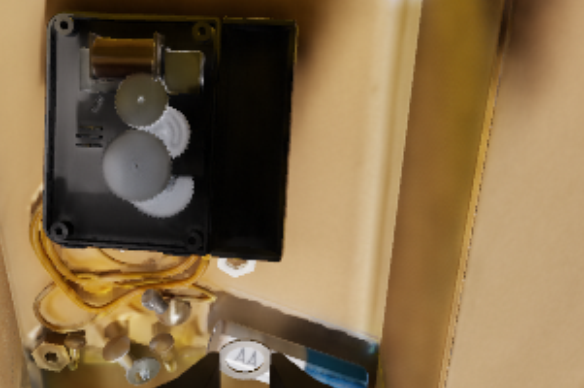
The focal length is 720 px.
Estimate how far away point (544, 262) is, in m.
0.163
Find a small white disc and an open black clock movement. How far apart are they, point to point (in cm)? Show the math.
Small white disc: pixel (241, 344), depth ~ 17.7 cm
Open black clock movement: pixel (231, 88), depth ~ 17.0 cm
Offset across the image ~ 6.2 cm
Depth offset = 17.7 - 17.0 = 0.7 cm
Distance = sqrt(offset across the image**2 + depth offset**2) = sqrt(6.2**2 + 0.7**2) = 6.2 cm
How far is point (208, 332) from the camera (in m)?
0.228
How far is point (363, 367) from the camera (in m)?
0.230
